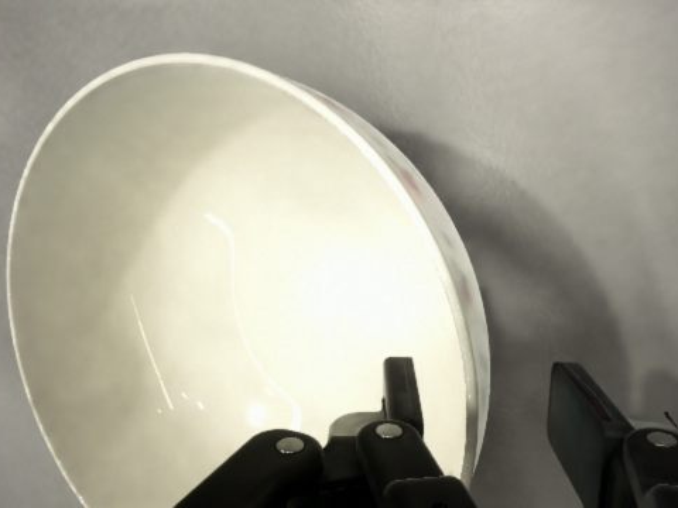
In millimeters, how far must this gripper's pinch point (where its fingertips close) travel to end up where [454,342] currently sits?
38

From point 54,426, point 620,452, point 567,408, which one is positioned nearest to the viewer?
point 620,452

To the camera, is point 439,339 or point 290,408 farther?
point 290,408

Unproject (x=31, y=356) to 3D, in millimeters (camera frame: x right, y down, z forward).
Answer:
(-115, 38, 239)

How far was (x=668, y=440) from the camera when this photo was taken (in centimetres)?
11.8

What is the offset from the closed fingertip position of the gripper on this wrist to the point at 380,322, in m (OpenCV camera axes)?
(-0.021, -0.011, 0.066)

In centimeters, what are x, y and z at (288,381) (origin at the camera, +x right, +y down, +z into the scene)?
(-2.0, 5.1, 25.9)

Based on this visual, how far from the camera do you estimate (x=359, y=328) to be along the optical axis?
0.785ft

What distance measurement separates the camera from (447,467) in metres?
0.197

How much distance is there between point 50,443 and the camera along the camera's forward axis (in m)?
0.237

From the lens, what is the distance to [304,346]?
0.833 feet

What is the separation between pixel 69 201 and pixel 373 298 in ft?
0.380

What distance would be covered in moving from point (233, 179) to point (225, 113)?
0.104 ft

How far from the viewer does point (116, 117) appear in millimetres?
212

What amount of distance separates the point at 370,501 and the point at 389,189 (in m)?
0.112

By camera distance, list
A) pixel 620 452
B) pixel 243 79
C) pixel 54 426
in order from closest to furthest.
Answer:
pixel 620 452 → pixel 243 79 → pixel 54 426

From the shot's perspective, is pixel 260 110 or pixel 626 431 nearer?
pixel 626 431

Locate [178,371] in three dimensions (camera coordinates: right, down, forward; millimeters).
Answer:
(-67, 49, 270)

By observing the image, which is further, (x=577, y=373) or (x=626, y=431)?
(x=577, y=373)

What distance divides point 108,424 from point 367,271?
0.120 m

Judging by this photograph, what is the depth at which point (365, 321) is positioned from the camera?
237mm

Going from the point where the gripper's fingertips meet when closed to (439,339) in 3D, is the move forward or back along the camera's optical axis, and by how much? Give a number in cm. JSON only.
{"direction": "forward", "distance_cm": 4.5}

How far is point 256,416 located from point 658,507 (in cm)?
18.8

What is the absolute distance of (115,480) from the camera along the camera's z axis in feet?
0.798

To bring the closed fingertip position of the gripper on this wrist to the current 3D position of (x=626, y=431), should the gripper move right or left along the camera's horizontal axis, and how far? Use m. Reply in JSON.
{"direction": "right", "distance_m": 0.020}

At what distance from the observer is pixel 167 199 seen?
25.2 cm

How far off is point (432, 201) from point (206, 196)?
11.6 cm
